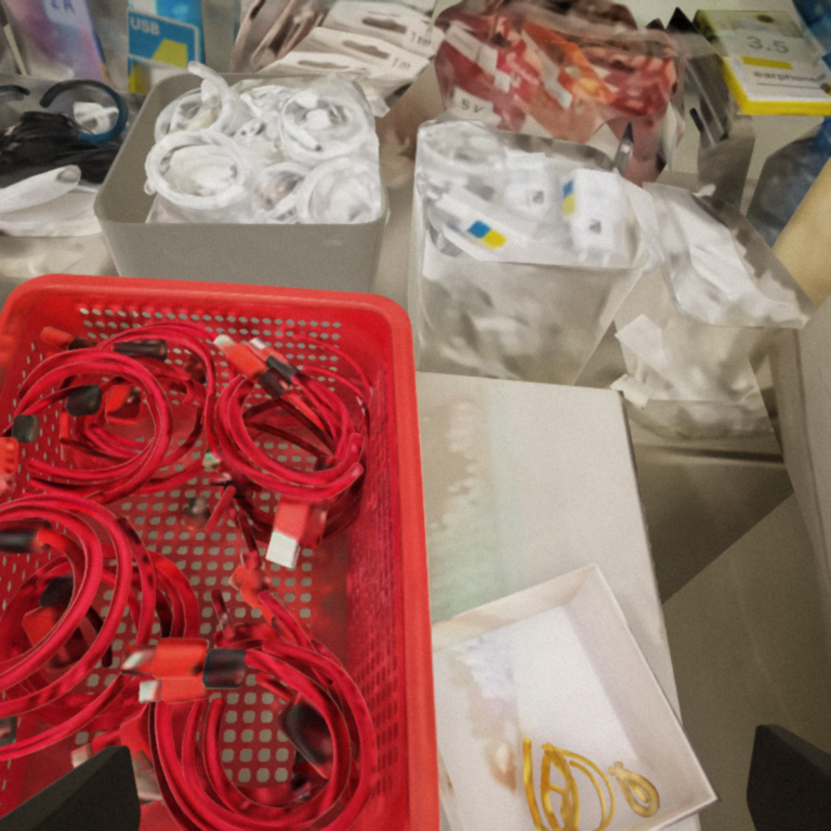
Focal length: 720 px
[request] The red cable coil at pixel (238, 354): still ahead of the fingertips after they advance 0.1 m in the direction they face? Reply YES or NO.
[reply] YES
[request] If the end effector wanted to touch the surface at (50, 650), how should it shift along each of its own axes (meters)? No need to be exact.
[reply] Left by 0.10 m, then down by 0.04 m, then forward by 0.08 m
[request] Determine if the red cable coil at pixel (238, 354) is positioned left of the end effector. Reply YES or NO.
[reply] YES
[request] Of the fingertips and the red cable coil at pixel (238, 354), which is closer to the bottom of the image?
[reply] The fingertips
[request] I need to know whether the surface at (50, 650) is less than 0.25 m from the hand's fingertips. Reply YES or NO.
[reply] YES
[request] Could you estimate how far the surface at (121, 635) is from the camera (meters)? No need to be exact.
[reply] Approx. 0.28 m
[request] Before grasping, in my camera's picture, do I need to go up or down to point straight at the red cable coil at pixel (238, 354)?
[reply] Up
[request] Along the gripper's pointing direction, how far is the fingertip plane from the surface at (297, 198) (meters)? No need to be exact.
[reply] Approx. 0.32 m
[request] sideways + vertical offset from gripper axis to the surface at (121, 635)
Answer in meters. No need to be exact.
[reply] Left by 0.12 m, then down by 0.09 m
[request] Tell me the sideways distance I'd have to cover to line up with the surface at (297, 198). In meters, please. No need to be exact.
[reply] Left by 0.07 m
